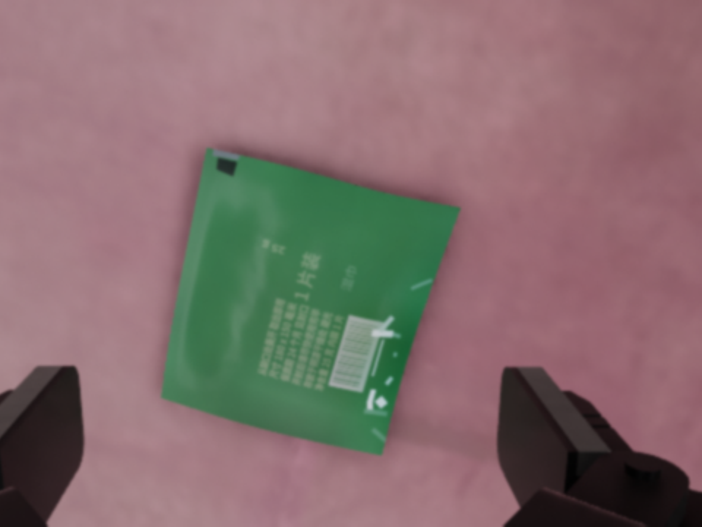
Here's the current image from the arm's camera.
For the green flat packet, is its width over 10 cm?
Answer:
nope
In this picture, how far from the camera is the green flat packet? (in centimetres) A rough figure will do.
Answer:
25
